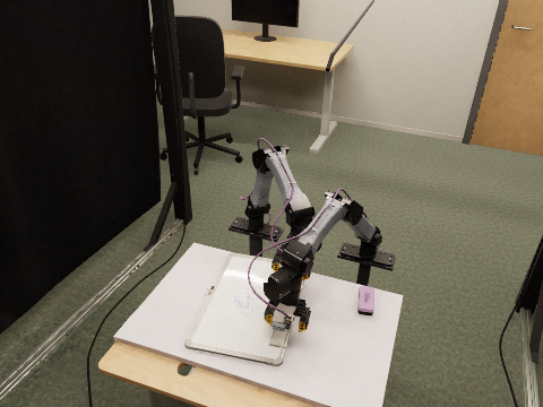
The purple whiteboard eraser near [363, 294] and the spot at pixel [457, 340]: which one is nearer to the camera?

purple whiteboard eraser near [363, 294]

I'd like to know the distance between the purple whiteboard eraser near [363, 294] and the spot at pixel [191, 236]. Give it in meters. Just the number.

1.51

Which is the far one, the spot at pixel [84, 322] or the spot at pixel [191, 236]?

spot at pixel [191, 236]

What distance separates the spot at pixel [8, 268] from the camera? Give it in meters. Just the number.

1.98

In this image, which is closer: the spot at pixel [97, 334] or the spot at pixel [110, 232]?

spot at pixel [97, 334]

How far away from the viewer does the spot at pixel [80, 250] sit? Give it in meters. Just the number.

2.41

